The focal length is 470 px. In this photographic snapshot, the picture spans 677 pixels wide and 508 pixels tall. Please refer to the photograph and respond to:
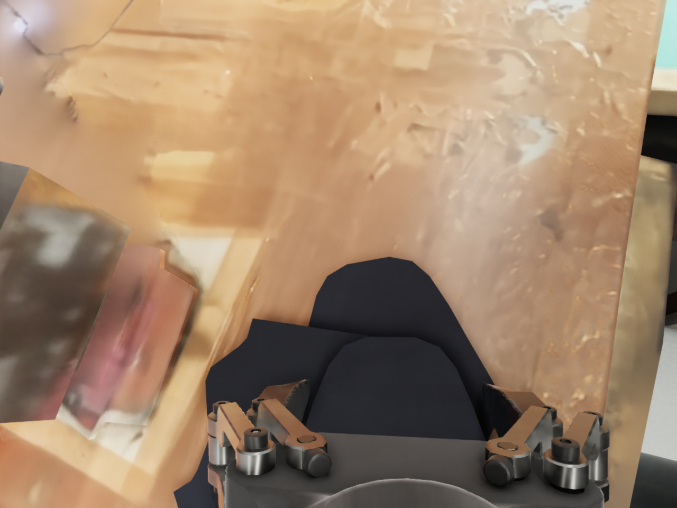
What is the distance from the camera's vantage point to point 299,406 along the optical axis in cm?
20.2

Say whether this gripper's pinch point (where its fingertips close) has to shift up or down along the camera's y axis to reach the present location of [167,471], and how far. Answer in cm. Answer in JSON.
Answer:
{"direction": "down", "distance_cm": 5.1}

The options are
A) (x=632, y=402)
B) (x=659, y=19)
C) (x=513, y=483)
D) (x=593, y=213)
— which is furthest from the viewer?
(x=632, y=402)

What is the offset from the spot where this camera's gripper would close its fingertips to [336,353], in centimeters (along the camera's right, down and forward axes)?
(-2.9, -1.3, 1.0)

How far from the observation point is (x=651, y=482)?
1.667 feet

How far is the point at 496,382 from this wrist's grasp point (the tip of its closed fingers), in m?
0.052

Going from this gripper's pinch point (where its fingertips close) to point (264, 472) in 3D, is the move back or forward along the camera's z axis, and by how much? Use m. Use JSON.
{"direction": "back", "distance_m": 0.115}

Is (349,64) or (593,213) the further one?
(349,64)

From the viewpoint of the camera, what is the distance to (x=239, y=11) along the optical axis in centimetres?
33.4

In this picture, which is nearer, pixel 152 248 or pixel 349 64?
pixel 152 248

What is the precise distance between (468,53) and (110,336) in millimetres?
277

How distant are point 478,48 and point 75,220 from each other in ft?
0.816

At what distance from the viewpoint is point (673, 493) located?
1.508 feet

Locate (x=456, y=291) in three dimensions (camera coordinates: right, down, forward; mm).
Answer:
(64, 20, 252)

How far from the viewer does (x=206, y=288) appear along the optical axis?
0.909 ft

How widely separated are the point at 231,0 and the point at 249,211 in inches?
6.57

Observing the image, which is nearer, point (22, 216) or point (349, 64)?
point (22, 216)

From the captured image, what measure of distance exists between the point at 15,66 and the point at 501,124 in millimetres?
356

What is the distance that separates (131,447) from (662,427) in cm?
84.4

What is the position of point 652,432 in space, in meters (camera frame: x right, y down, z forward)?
(0.516, 0.293, 0.770)

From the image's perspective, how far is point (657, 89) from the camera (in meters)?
0.455

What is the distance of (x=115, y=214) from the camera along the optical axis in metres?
0.303

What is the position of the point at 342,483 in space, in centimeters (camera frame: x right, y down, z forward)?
(0.1, 5.6, 11.4)

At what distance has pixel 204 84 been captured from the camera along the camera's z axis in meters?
0.321

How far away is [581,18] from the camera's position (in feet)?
0.943

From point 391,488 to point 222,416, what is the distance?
0.241ft

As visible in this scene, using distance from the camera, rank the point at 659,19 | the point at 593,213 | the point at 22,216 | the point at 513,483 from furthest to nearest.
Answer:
the point at 659,19 → the point at 593,213 → the point at 22,216 → the point at 513,483
